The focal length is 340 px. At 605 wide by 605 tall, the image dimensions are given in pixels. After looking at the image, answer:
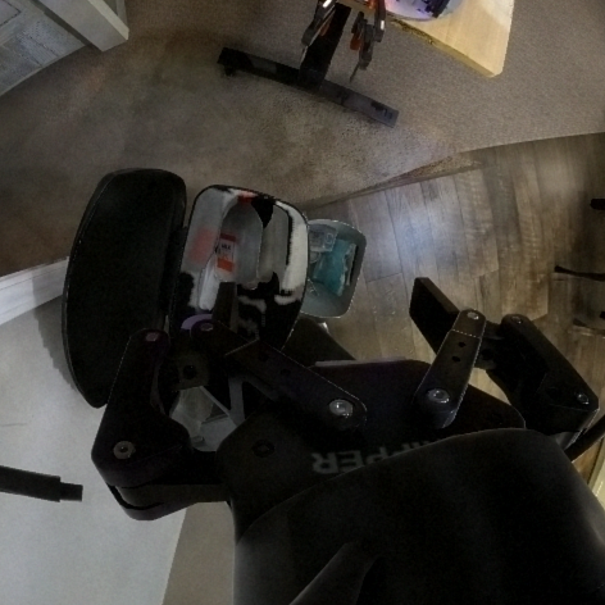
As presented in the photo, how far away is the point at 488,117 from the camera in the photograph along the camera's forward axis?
1149 millimetres

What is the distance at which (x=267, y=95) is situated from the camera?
3.541 ft

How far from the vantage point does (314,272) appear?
49.20 inches

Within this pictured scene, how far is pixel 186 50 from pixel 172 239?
921 millimetres

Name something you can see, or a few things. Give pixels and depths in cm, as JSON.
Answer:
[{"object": "small grey open wastebasket", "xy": [332, 308], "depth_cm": 107.1}, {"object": "light blue wrapper", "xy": [333, 268], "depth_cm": 115.4}, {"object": "milk jug", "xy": [240, 233], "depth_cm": 90.7}, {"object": "bar clamp", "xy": [364, 39], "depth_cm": 45.5}]

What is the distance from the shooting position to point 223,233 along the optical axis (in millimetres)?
936

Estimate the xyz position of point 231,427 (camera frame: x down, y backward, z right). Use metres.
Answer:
(0.276, -0.708, -0.152)

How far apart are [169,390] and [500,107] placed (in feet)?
5.296

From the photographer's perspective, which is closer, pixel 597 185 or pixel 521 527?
pixel 521 527

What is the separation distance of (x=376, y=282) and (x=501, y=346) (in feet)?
3.990

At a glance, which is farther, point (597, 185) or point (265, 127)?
point (597, 185)

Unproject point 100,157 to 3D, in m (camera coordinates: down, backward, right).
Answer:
(-0.551, -1.086, -0.788)

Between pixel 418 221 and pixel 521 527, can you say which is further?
pixel 418 221

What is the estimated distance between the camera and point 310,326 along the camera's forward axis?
120.5 cm

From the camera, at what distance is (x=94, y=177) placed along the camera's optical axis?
1106 millimetres

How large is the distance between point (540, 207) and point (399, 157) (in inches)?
29.65

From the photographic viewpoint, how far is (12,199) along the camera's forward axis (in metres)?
1.085

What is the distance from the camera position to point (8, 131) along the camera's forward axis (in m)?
0.992
